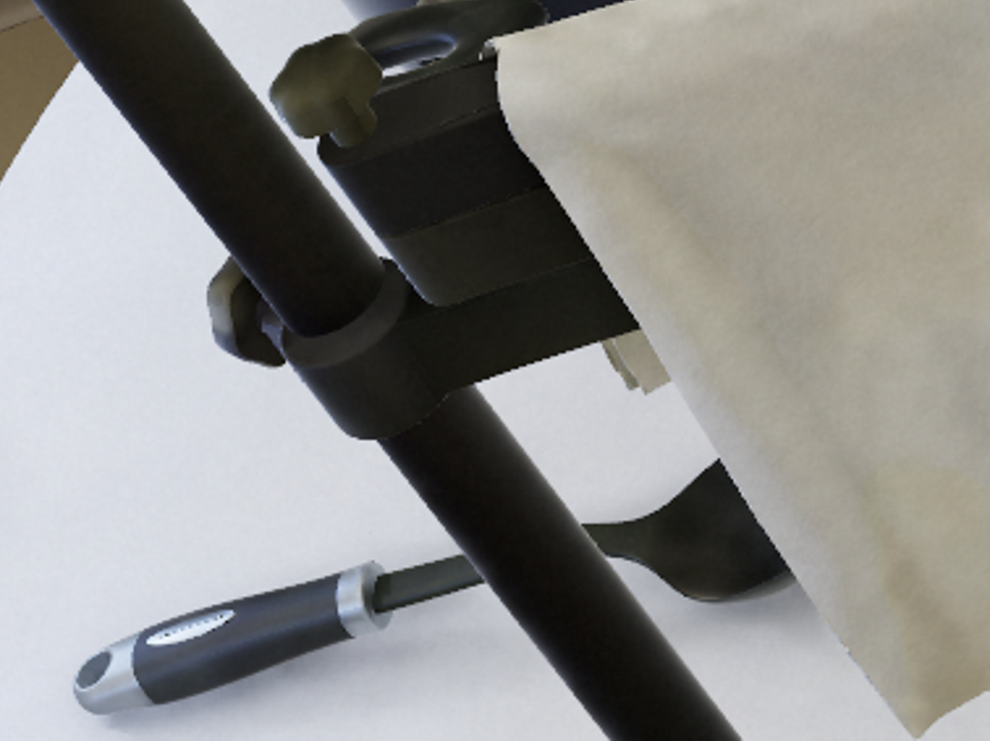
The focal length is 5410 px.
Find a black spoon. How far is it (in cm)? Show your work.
Pixel: (168, 666)
Endpoints: (264, 592), (288, 662)
Apparent size = √((288 - 264)² + (662 - 592)²) = 74 px
Physical size ≈ 2.5 cm
Depth = focal length × physical size / apparent size = 5410 × 2.5 / 74 = 182.8 cm
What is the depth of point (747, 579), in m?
1.73
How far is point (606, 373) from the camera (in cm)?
184.4
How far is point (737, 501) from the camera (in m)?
1.75
